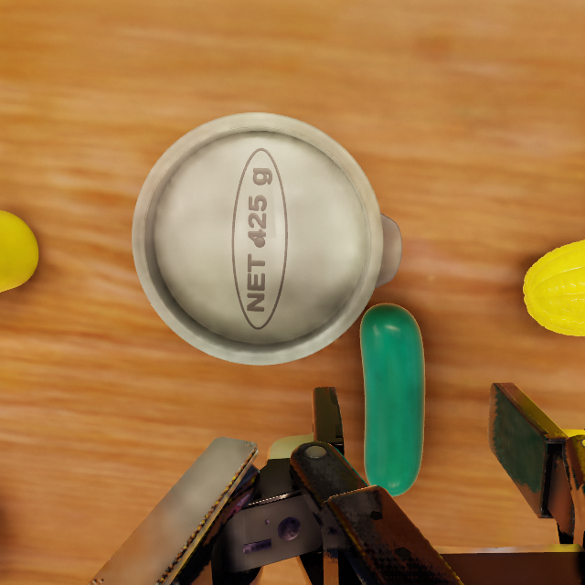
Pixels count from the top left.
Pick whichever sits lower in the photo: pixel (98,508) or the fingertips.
pixel (98,508)
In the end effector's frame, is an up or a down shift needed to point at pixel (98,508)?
down
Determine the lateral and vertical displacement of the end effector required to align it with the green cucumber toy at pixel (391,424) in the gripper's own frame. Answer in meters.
0.003 meters to the left and 0.013 meters down
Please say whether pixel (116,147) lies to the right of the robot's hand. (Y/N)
N
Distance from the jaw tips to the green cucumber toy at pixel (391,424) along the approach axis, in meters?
0.015 meters
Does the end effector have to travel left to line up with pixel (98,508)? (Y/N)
Y
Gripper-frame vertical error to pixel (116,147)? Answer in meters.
0.082 meters up
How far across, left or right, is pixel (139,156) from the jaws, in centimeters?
9.3 centimeters to the left
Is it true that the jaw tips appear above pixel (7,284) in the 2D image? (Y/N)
N
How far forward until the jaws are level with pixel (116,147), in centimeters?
4.0 centimeters
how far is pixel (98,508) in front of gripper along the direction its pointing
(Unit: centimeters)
3.7 centimeters
